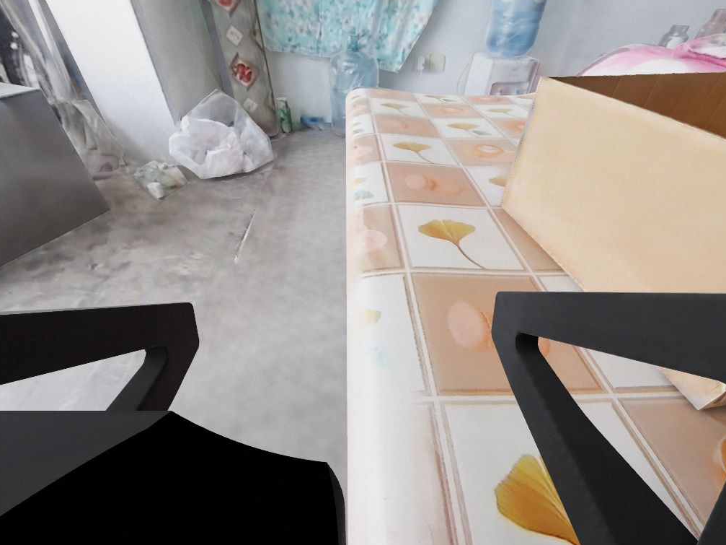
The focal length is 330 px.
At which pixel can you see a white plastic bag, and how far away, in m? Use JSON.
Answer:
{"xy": [226, 132], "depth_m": 1.367}

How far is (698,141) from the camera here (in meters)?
0.164

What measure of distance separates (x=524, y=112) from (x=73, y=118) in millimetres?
1518

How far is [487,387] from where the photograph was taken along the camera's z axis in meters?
0.181

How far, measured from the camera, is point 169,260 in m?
1.035

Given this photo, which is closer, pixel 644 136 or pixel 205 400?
pixel 644 136

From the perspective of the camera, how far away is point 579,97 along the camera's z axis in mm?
230

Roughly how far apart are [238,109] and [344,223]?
2.504 ft

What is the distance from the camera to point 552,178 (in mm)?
264

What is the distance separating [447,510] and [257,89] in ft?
6.297

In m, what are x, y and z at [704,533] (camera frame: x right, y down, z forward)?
(0.040, 0.031, 0.038)

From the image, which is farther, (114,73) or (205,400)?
(114,73)

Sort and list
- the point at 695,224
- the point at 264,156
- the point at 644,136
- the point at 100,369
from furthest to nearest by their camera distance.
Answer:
1. the point at 264,156
2. the point at 100,369
3. the point at 644,136
4. the point at 695,224

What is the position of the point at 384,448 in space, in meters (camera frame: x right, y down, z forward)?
(0.010, 0.085, 0.157)

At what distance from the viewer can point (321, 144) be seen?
71.27 inches

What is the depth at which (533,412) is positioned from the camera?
0.073m

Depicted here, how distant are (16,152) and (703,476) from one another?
1.503 m

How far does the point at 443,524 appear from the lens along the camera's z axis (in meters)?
0.136
